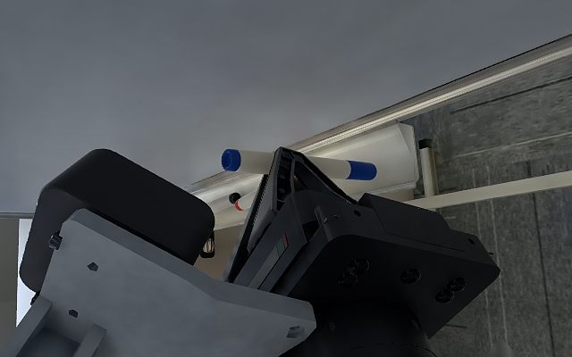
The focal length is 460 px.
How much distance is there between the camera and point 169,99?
22.8cm

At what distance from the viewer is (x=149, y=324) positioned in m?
0.119

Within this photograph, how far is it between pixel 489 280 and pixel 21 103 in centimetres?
21.6

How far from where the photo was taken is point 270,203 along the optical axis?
0.521 feet

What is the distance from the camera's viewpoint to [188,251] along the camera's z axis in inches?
4.61

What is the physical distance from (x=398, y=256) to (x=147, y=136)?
0.656 feet

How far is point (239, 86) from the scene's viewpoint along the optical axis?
217 mm

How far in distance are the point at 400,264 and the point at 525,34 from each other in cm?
11.6

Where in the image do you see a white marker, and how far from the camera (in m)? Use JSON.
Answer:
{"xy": [246, 159], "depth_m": 0.212}

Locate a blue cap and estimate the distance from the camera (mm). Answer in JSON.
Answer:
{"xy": [371, 172], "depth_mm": 265}

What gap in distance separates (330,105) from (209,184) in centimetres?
20.3

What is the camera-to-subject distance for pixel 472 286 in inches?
5.80

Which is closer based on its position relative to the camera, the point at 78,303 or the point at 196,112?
the point at 78,303

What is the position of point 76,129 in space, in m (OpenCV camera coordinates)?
(-0.120, -0.028, 0.265)

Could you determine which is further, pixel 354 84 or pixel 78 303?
pixel 354 84

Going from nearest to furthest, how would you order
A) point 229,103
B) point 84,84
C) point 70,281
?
point 70,281 → point 84,84 → point 229,103

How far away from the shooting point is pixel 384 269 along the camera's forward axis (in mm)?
131

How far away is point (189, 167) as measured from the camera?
0.372 meters

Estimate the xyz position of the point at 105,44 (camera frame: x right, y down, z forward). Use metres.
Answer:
(-0.067, -0.050, 0.171)
